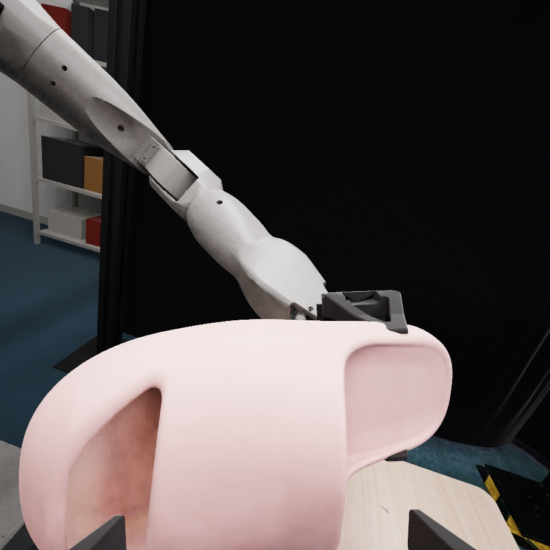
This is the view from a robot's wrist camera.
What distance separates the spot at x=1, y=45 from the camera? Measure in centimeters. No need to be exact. 44 centimetres
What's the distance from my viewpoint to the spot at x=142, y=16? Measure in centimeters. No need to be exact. 101 centimetres
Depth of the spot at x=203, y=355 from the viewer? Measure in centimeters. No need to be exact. 14 centimetres
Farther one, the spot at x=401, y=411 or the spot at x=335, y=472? the spot at x=401, y=411
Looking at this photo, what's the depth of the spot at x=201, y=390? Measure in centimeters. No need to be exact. 13 centimetres
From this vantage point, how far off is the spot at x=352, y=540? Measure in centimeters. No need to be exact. 44 centimetres
